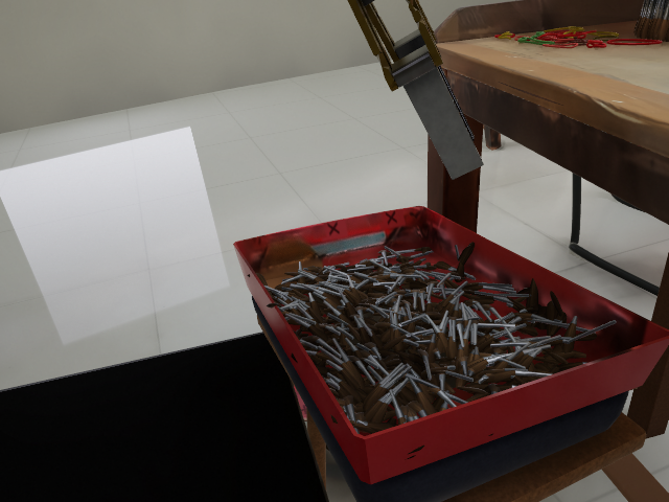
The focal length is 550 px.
### Check which of the surface at (521,261) and the surface at (450,499) is farther from the camera.
The surface at (521,261)

### The surface at (629,443) — depth? [cm]
42.1 cm

### Along the viewing direction, how far away is the surface at (643,352)? [cm]
36.7 cm

### For the surface at (536,476) and the surface at (264,305), which is farther from the camera?
The surface at (264,305)

### Tell me the distance from the viewpoint to the surface at (363,336). [cm]
45.2 cm

